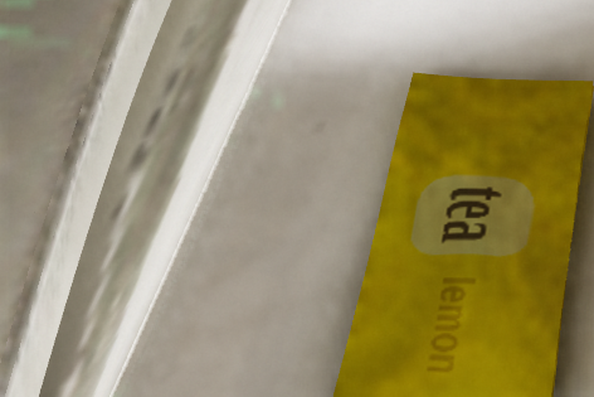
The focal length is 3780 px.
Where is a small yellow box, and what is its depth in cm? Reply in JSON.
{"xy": [443, 206], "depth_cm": 51.9}
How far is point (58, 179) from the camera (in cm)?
55.9
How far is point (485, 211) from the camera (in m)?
0.517
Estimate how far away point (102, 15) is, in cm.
58.7
